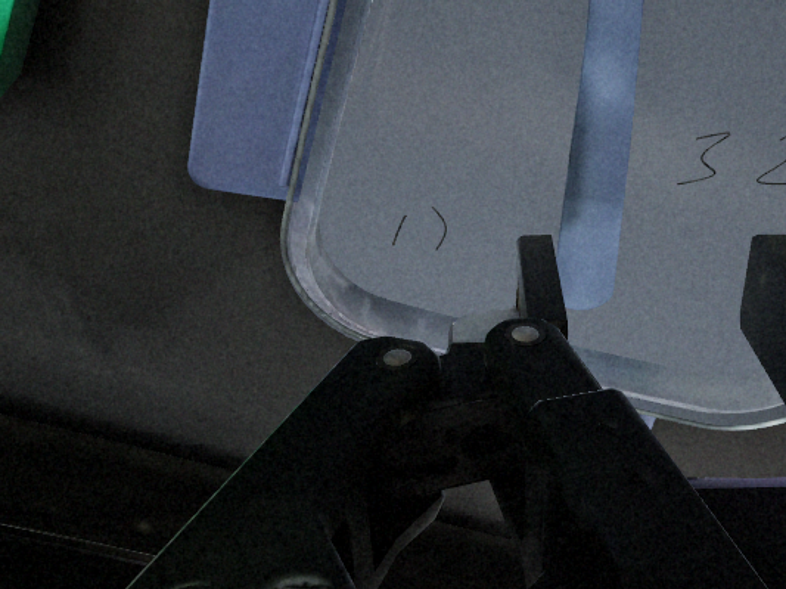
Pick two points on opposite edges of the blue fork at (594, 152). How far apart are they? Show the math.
Real span ~ 1.5 cm
Opposite edges: (569, 150), (629, 157)
Span in the image = sqrt((629 - 569)**2 + (157 - 150)**2) = 60 px
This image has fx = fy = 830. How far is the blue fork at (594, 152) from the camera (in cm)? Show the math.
Depth = focal length * real span / span in the image = 830 * 1.5 / 60 = 20.8 cm
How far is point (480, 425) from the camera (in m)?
0.118
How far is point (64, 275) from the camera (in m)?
0.241
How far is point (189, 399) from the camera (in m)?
0.277
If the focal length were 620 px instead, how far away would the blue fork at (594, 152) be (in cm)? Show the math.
Depth = focal length * real span / span in the image = 620 * 1.5 / 60 = 15.5 cm
